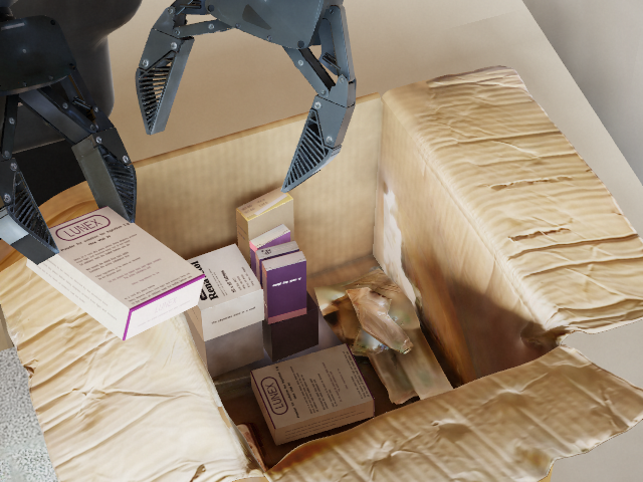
In this image, the depth of the beige box at 280,205 is roughly 1.30 metres.
In this image, the depth of the plastic packet at 379,324 is roughly 1.37 metres.
In this image, the depth of the small purple box at 277,286 is roughly 1.30 metres.
In this image, the depth of the medicine box at 130,267 is roughly 0.96 metres.
